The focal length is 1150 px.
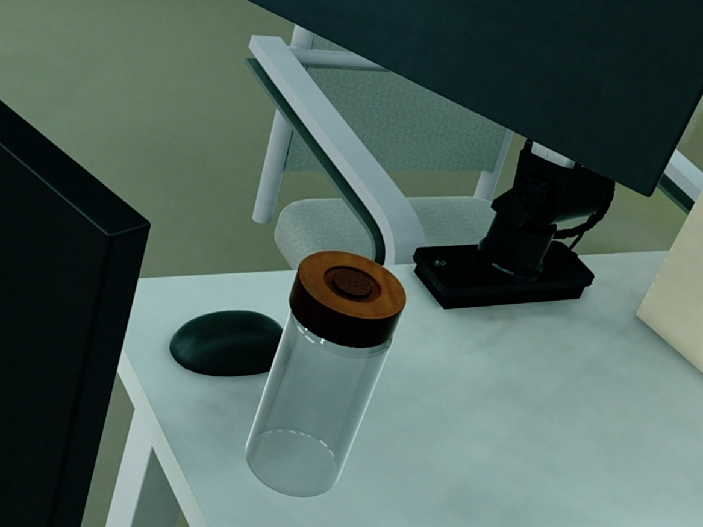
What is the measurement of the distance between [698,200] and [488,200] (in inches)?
35.93

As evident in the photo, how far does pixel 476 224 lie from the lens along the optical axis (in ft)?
6.347

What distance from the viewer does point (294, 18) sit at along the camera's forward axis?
496mm

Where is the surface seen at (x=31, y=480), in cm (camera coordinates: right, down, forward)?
(-13.4, 9.1, 48.3)

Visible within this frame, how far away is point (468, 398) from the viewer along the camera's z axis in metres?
1.033

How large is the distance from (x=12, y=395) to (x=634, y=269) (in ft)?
3.187

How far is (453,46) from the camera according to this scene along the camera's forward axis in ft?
1.560

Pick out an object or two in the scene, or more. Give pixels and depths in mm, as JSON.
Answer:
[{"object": "clear glass jar", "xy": [307, 383], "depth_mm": 808}, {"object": "computer mouse", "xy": [211, 353], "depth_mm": 950}, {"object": "brown wooden jar lid", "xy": [323, 293], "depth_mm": 782}]

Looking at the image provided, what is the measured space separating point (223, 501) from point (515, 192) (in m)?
0.444

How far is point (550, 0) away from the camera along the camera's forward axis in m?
0.453

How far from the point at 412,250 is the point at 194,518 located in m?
0.610

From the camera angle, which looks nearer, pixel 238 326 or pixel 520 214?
pixel 238 326

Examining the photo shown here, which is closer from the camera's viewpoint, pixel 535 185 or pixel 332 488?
pixel 332 488

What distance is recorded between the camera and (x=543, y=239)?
1.144m

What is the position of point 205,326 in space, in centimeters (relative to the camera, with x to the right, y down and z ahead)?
(-12.2, 5.2, 96.1)

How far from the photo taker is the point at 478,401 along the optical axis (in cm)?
103.3

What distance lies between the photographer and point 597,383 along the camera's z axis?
1.112m

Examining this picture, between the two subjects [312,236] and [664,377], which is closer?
[664,377]
